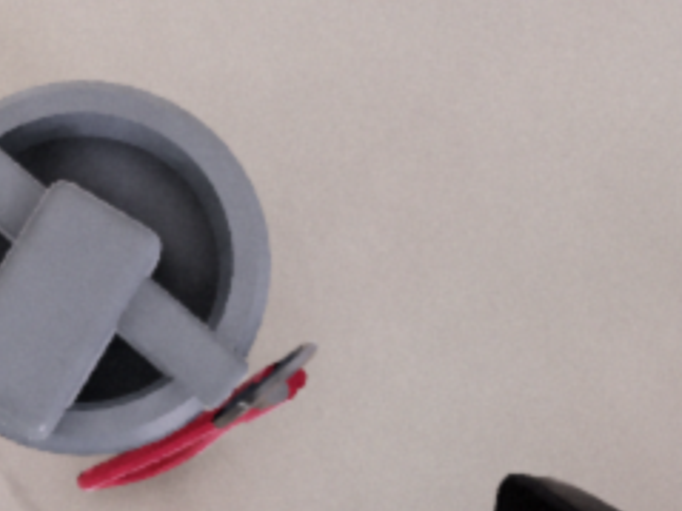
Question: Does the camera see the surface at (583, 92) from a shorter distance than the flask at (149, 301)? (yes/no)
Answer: No

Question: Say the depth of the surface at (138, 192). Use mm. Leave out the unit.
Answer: 198

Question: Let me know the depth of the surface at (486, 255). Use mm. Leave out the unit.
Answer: 356

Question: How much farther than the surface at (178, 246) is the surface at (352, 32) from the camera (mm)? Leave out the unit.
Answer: 163

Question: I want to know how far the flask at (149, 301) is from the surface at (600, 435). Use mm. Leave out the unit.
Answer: 216

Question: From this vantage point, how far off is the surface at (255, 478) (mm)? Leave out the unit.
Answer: 323

